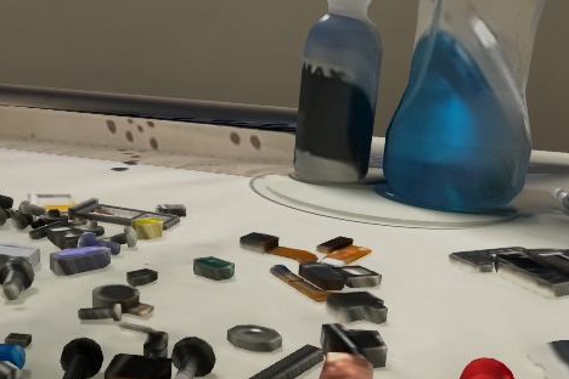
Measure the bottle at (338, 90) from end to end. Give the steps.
Actual size ≈ 7.2 cm
Endpoints: (327, 180), (349, 2)
Apparent size = √((349 − 327)² + (180 − 2)²) = 179 px
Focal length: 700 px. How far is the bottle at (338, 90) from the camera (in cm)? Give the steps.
Depth = focal length × actual size / apparent size = 700 × 7.2 / 179 = 28.2 cm
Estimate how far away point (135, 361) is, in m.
0.121
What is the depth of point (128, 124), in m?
0.355
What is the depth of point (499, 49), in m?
0.257
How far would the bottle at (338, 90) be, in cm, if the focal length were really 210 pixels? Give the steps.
Depth = focal length × actual size / apparent size = 210 × 7.2 / 179 = 8.4 cm
